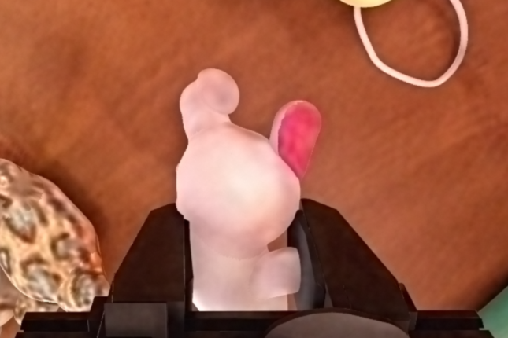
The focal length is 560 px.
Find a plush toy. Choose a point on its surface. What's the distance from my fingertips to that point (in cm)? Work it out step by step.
Where the fingertips would meet: at (241, 233), depth ≈ 16.1 cm
Plush toy: at (228, 199), depth ≈ 13.7 cm
Forward = object depth − fingertip depth = 13.7 − 16.1 = -2.4 cm
Right of the fingertips ≈ -0.5 cm
Down from the fingertips ≈ -1.2 cm
Distance = √(forward² + right² + down²) = √((-2.4)² + (-0.5)² + (-1.2)²) = 2.7 cm
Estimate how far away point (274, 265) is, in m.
0.145
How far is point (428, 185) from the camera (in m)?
0.194
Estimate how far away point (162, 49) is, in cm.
17.7
